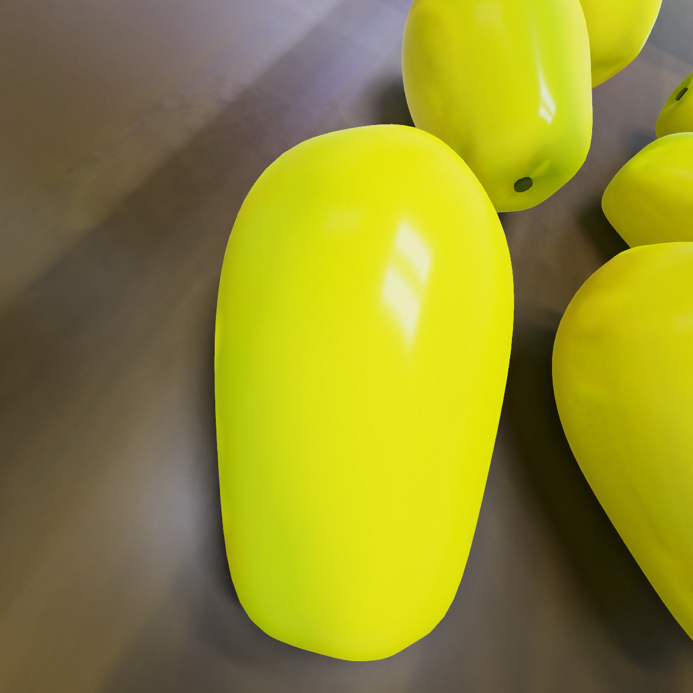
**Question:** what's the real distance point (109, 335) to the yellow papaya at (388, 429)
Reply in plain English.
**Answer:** The vector from point (109, 335) to the yellow papaya at (388, 429) has a length of 8.9 centimetres.

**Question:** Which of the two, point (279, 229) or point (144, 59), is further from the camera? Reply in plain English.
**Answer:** Of point (279, 229) and point (144, 59), the more remote from the camera is point (144, 59).

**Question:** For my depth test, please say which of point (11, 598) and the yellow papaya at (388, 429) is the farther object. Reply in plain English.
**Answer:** Checking point (11, 598) against the yellow papaya at (388, 429), the farther from the camera turns out to be point (11, 598).

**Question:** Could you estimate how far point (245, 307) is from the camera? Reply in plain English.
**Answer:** The z-distance from the camera to point (245, 307) is 6.5 centimetres.

